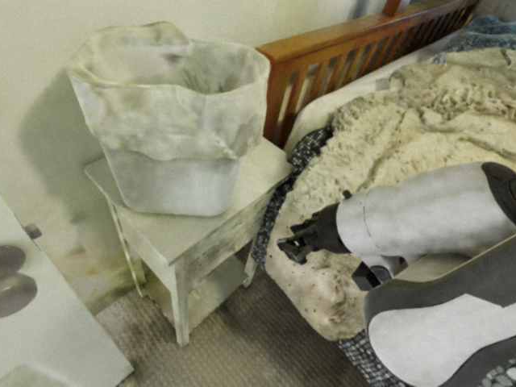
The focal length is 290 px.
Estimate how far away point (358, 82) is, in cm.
90.1
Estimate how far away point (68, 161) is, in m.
0.618
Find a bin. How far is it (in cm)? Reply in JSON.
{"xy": [146, 109], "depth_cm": 37.5}
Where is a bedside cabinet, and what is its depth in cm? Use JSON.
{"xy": [180, 247], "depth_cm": 53.0}
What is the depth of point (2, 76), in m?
0.450
